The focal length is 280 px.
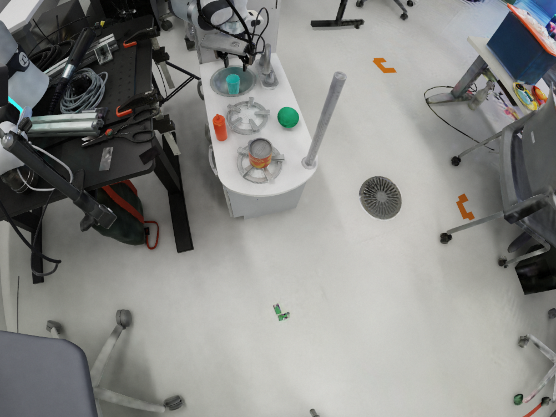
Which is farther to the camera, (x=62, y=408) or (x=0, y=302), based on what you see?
(x=0, y=302)

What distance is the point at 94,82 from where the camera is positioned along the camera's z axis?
20.86 inches

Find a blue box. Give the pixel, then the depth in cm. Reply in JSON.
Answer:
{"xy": [512, 40], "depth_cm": 85.9}

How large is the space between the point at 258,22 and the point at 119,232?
820 mm

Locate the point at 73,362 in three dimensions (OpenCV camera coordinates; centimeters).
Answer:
(-55.0, 41.5, 53.3)

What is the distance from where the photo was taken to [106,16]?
1.421 metres

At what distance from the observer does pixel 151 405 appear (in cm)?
81.3

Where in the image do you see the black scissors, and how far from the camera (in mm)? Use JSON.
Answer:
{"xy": [104, 137], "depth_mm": 511}

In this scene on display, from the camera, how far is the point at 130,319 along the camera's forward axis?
3.279ft

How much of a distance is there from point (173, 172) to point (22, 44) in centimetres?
92.9

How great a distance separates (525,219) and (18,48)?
172.3 cm

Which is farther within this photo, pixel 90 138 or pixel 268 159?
pixel 268 159

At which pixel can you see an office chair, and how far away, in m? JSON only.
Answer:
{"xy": [57, 385], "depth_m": 0.495}

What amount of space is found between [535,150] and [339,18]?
5.155 feet

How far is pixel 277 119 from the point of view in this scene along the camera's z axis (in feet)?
2.839

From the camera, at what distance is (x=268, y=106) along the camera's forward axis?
0.882 meters

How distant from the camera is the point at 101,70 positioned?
0.575 m

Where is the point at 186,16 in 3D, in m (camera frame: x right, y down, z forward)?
(-0.231, -0.489, 0.571)

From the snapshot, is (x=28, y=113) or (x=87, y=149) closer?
(x=28, y=113)

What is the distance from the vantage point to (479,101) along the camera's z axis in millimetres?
1522
